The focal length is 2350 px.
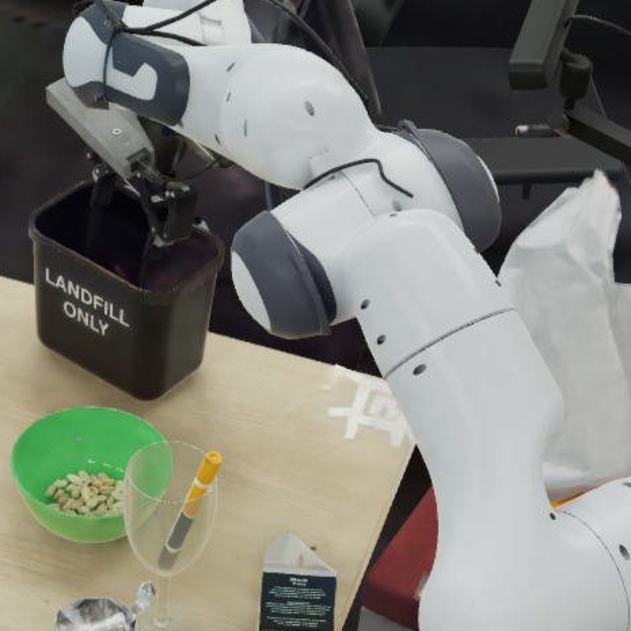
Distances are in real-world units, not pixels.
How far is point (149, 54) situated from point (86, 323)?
1.616ft

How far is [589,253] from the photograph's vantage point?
8.468ft

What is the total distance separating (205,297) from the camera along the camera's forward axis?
7.904 ft

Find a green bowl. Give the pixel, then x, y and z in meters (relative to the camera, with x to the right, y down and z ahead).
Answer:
(99,447), at (-0.215, 0.131, 2.353)

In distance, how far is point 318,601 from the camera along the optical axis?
216.6cm

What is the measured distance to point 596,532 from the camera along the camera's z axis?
166.5 cm

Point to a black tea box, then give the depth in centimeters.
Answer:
[301, 616], 215.0 centimeters

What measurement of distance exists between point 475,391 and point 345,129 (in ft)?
0.881

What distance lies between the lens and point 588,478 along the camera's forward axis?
2.578 m

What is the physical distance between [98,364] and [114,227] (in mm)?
155

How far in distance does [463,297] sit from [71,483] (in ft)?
2.480

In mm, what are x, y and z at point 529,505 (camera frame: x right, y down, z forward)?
(150, 133, 1648)

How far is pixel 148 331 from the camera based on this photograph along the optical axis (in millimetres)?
2370

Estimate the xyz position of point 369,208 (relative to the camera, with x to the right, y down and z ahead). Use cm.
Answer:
(4.1, -8.2, 179.2)

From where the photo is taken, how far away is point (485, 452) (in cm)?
166.8

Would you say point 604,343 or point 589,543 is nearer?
point 589,543

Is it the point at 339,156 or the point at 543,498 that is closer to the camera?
the point at 543,498

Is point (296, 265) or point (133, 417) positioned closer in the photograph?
point (296, 265)

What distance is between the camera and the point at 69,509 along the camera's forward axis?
231.6cm
